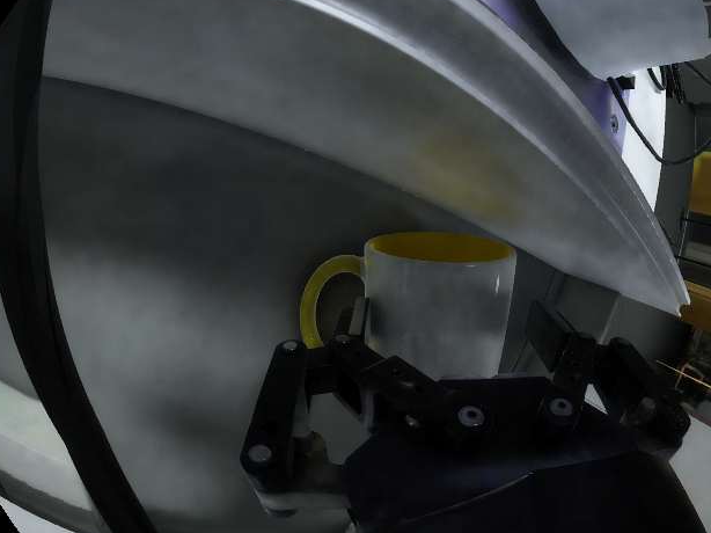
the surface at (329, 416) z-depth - 21.5cm
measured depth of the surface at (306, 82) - 6.9cm
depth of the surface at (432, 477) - 5.7cm
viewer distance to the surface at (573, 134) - 6.1cm
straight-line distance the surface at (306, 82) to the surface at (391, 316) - 10.4cm
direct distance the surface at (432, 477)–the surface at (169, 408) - 19.5cm
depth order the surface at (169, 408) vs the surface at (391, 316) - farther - the surface at (169, 408)
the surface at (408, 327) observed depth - 13.5cm
